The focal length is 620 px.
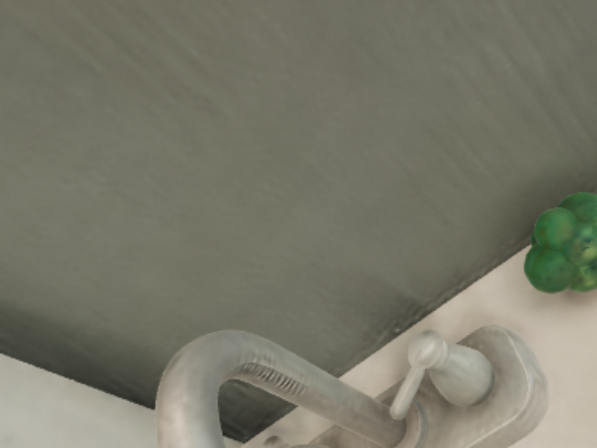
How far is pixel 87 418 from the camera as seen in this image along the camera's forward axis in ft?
1.117

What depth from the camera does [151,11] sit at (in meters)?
0.235

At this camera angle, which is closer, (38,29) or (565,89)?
(38,29)

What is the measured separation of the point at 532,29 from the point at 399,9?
6.0 cm

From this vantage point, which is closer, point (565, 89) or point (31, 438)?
point (565, 89)

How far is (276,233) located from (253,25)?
4.07 inches

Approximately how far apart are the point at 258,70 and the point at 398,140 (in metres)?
0.071

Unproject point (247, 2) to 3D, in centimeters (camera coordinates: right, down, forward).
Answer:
(-1.7, -8.0, 23.6)

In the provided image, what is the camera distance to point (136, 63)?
246 millimetres

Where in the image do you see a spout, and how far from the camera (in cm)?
[207,358], 21.7 cm

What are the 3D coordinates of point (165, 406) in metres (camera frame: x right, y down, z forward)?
(-0.040, 0.056, 0.200)

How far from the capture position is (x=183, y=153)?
0.273m

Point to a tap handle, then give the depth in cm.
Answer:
[459,364], 27.7 cm

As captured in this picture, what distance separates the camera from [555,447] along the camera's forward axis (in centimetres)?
26.6

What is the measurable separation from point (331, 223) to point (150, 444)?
0.163 metres

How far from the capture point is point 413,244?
0.326 meters

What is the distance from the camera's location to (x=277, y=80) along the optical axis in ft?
0.843

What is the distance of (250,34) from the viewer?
0.244 m

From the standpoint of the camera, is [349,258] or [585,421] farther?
[349,258]
